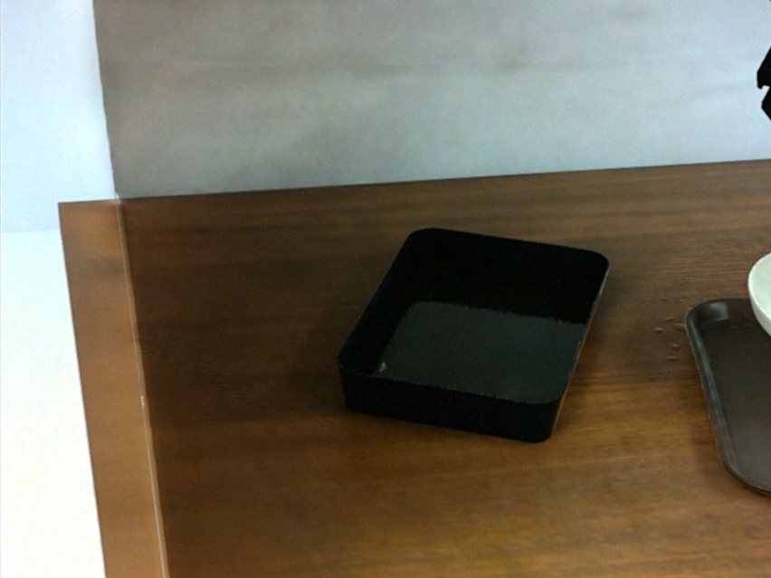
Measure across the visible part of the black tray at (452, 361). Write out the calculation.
True span ≈ 19.0 cm
Opposite edges: (362, 312), (581, 350)
Span in the image = sqrt((581 - 362)^2 + (350 - 312)^2) = 222 px
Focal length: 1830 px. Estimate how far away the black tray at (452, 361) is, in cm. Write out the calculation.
Distance from the camera = focal length * true span / span in the image = 1830 * 19.0 / 222 = 156.6 cm
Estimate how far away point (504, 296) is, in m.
1.639
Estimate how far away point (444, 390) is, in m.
1.429
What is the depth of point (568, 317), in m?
1.611
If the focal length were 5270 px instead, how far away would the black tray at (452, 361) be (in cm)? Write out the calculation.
Distance from the camera = focal length * true span / span in the image = 5270 * 19.0 / 222 = 451.0 cm
